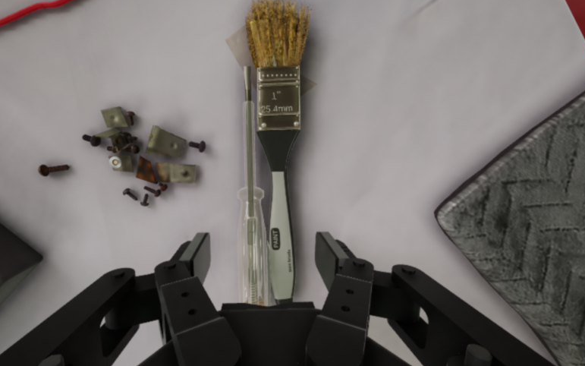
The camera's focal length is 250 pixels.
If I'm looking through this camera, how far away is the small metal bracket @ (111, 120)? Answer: 13.9 cm
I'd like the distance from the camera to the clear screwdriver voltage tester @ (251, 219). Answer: 14.9 cm
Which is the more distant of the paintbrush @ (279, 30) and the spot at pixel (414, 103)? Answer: the spot at pixel (414, 103)
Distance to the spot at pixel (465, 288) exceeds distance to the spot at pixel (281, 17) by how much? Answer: 6.4 cm
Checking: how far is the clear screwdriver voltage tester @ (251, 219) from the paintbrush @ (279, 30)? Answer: 11.0 cm
